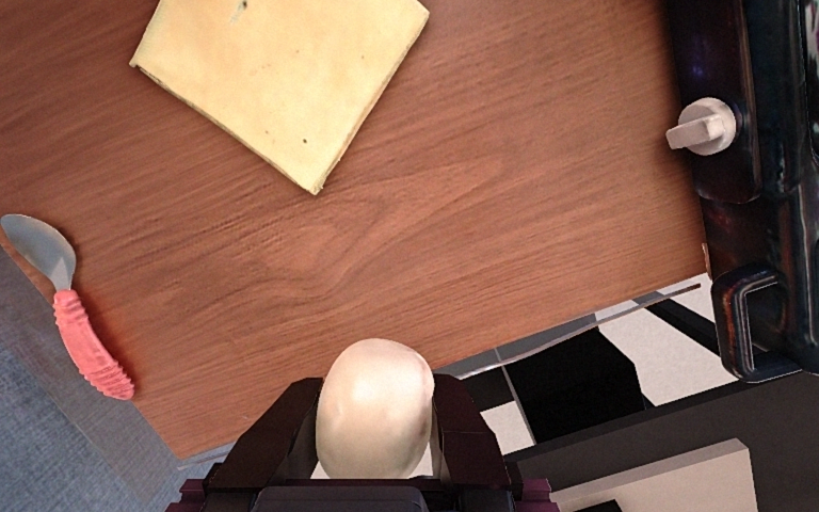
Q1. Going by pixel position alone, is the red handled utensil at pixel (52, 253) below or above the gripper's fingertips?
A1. Above

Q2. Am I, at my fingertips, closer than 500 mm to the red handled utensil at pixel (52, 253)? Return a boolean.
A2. True

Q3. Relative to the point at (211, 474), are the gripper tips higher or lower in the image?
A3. Higher

